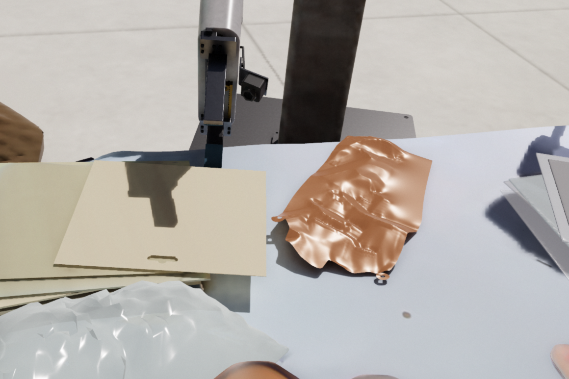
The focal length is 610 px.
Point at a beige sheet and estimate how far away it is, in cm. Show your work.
Location: (207, 234)
Edge pixels: (74, 212), (266, 223)
Span in the image = sqrt((266 - 74)^2 + (223 - 212)^2) = 192 px
Real span: about 19.1 cm
Distance from the camera = focal length * real span / span in the image = 610 * 19.1 / 192 = 60.7 cm
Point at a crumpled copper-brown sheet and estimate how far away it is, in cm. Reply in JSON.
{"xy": [363, 235], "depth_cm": 63.6}
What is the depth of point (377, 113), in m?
1.701
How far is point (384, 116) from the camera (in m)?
1.688
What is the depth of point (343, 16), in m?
1.205
